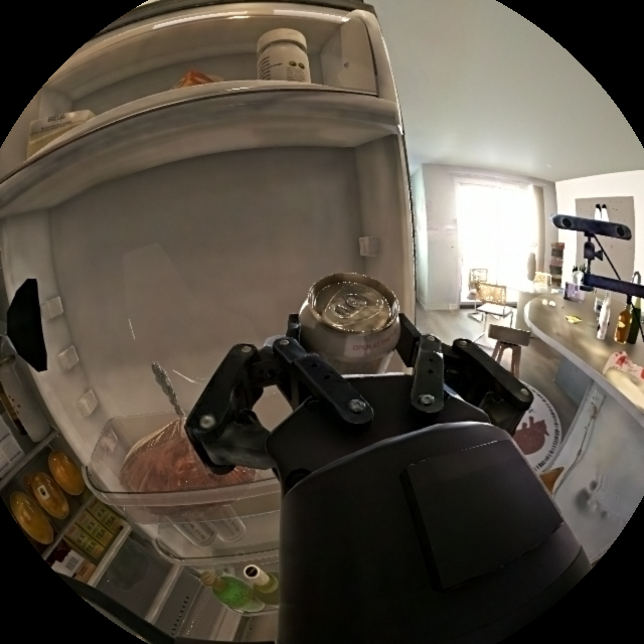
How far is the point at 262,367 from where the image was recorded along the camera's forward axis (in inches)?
4.61

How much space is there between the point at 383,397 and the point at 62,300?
0.350m

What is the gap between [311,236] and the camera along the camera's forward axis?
260 millimetres

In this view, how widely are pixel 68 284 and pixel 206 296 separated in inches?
7.34

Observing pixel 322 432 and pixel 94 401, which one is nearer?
pixel 322 432

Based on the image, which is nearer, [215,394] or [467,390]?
[215,394]

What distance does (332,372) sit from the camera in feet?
0.310

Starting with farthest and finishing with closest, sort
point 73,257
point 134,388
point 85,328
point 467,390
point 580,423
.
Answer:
1. point 580,423
2. point 134,388
3. point 85,328
4. point 73,257
5. point 467,390

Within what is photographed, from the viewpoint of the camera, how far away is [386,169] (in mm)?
200

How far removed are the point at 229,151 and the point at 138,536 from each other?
106.9cm

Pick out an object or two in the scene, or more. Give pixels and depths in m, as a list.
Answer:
- stool [499,334]: 1.560 m
- green bottle [233,590]: 0.249 m

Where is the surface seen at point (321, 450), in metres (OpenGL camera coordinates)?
(0.000, -0.039, -0.069)

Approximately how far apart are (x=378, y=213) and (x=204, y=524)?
52.3cm

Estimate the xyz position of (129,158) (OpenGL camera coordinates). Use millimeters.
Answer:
(-163, 138, -137)

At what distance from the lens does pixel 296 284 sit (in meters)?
0.271

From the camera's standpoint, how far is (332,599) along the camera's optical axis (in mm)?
22

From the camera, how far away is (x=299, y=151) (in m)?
0.227

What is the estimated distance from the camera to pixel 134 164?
0.515ft
